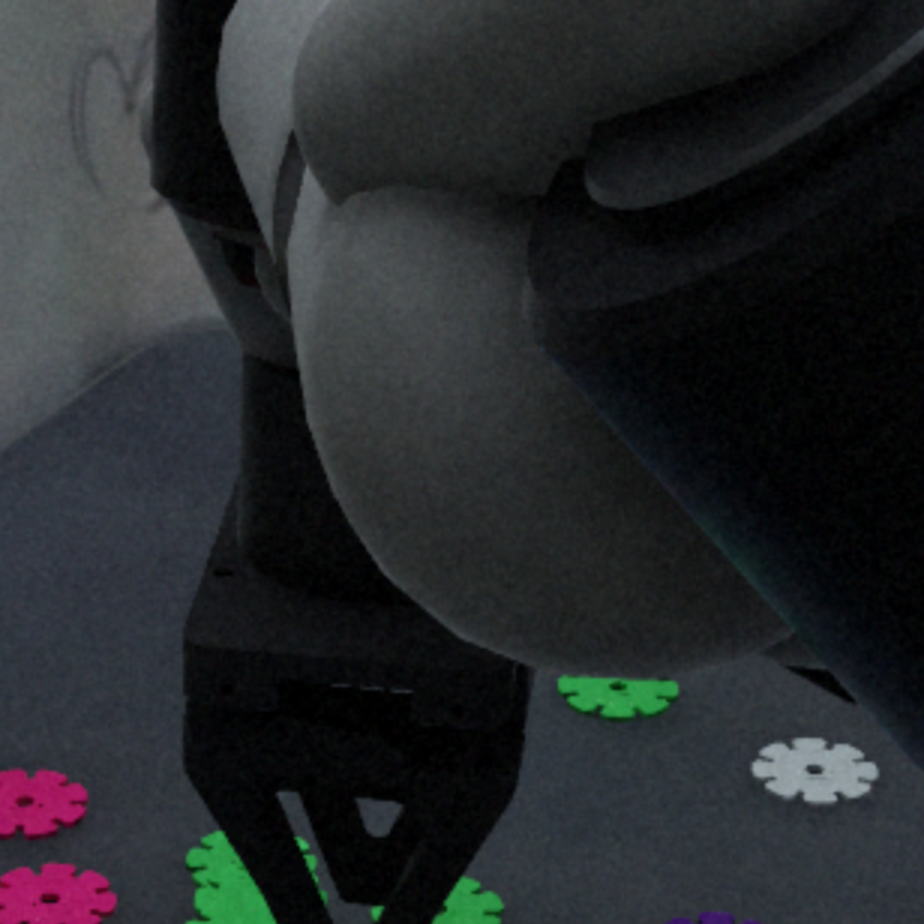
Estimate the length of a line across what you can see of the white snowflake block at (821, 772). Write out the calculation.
Real span: about 3.3 cm
Edge pixels: (753, 772), (878, 772)
Span in pixels = 878 - 753 = 125 px
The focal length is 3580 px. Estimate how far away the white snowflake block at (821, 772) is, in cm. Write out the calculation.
Distance = focal length * real span / span in pixels = 3580 * 3.3 / 125 = 94.5 cm
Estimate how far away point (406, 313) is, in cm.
36.8
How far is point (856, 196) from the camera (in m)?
0.288
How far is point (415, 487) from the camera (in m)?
0.373
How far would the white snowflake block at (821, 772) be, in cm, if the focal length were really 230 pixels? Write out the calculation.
Distance = focal length * real span / span in pixels = 230 * 3.3 / 125 = 6.1 cm
